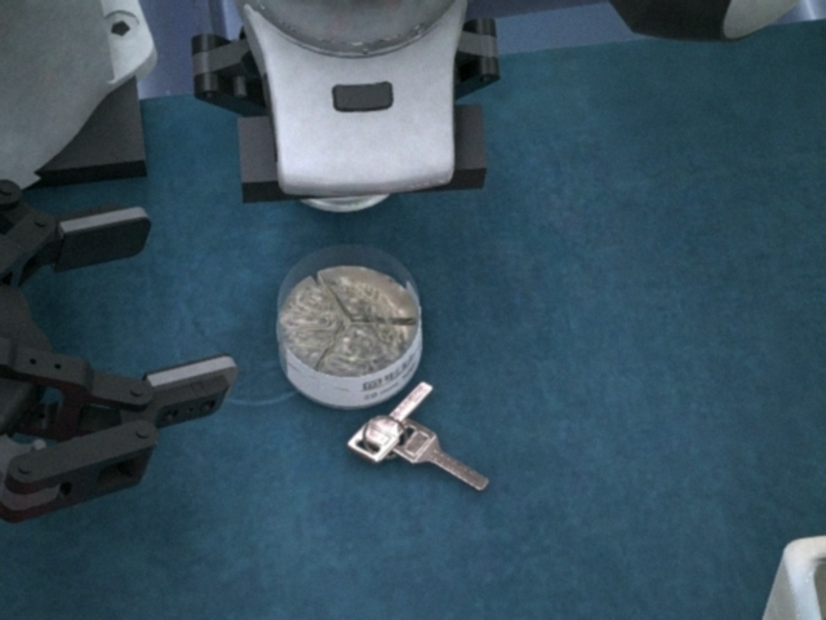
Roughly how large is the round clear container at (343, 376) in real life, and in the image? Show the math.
Real size: about 6.8 cm
Edges: (346, 244), (352, 409)
Size in pixels = sqrt((352 - 346)^2 + (409 - 244)^2) = 165 px
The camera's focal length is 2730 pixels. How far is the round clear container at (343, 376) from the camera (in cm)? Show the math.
Depth = focal length * real size / size in pixels = 2730 * 6.8 / 165 = 112.5 cm
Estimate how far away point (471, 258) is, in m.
1.158
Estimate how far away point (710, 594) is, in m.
1.075
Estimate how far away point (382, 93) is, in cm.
97.1
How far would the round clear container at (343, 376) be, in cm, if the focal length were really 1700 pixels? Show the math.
Depth = focal length * real size / size in pixels = 1700 * 6.8 / 165 = 70.1 cm
